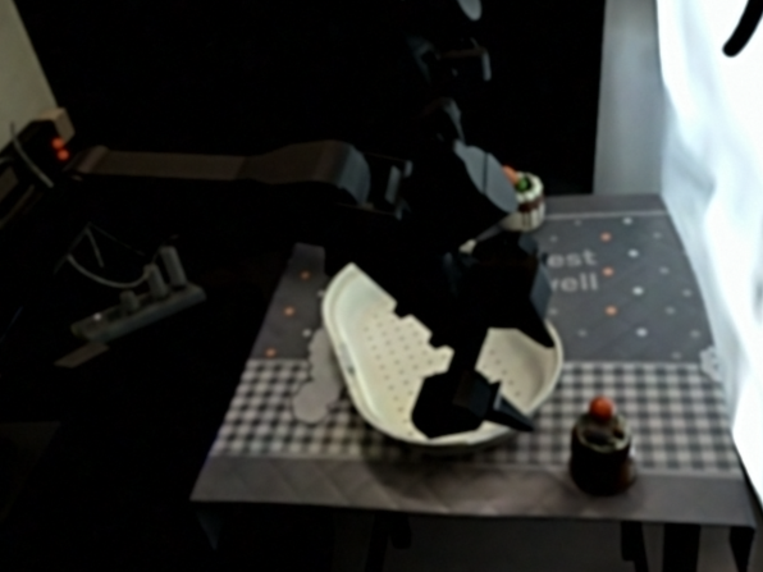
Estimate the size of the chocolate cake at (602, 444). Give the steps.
Real size ≈ 8.9 cm
Edges: (602, 397), (602, 496)
Apparent size = 496 − 397 = 99 px
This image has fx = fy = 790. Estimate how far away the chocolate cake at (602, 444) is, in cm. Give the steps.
Depth = focal length × real size ÷ apparent size = 790 × 8.9 ÷ 99 = 71.0 cm
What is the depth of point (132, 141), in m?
1.14
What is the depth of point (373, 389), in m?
0.85
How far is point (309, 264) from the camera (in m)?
1.06
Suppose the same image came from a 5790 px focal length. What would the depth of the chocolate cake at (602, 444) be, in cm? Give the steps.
Depth = focal length × real size ÷ apparent size = 5790 × 8.9 ÷ 99 = 520.5 cm
